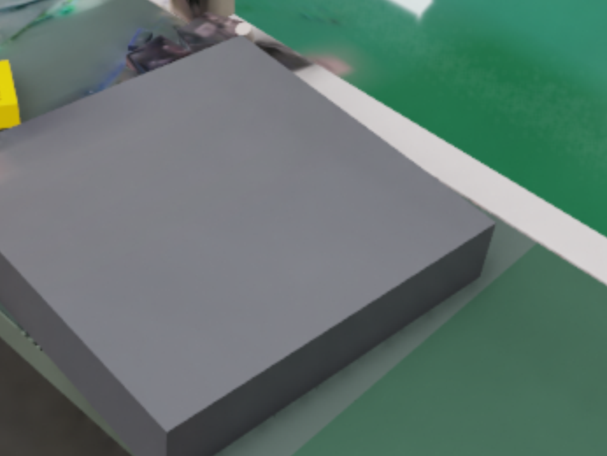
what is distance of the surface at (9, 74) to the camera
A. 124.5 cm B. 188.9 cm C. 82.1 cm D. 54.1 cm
C. 82.1 cm

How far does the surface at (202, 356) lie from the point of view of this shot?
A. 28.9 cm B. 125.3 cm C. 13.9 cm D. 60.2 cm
D. 60.2 cm

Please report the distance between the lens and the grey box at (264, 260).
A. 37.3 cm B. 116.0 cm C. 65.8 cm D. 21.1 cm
C. 65.8 cm

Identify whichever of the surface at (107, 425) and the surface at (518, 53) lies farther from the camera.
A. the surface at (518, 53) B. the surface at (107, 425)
A. the surface at (518, 53)

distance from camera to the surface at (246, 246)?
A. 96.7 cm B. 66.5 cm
B. 66.5 cm

